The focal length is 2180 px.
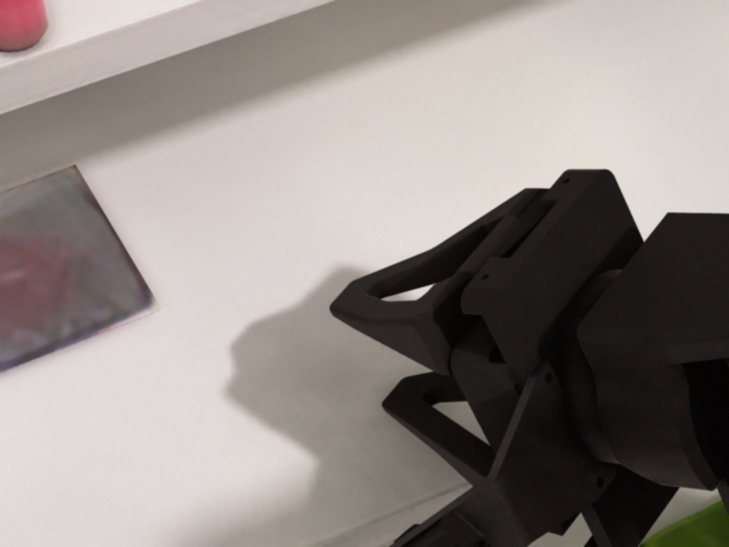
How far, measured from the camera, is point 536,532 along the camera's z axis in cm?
61.3

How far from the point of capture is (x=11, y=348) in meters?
0.774

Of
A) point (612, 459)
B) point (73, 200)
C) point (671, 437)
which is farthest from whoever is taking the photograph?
point (73, 200)

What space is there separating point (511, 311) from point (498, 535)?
6.2 centimetres

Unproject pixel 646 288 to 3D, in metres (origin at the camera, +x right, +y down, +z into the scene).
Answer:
(0.077, 0.004, 0.597)

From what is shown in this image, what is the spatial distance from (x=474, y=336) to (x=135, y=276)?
0.203 metres

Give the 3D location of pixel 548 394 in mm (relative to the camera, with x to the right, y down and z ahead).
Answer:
(52, 34, 615)

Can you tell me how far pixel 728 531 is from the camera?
982mm

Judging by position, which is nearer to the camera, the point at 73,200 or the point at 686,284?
the point at 686,284

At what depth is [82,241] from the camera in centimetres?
80.7

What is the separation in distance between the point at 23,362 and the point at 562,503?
0.772 feet

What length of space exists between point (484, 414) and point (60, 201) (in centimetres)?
24.8

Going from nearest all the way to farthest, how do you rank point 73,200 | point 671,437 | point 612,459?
point 671,437, point 612,459, point 73,200

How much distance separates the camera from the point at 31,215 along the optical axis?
817mm

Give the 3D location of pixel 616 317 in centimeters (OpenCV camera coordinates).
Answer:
(6.8, 1.2, 59.1)

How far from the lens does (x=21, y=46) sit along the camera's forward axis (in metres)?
0.517

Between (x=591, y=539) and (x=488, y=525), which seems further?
(x=591, y=539)

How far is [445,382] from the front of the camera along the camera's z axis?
2.334ft

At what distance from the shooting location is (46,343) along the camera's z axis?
0.776 meters

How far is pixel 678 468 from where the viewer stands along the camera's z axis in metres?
0.595

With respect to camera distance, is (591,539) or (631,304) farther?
(591,539)

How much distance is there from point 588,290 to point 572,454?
4.7 centimetres

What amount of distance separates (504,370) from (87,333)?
0.214m
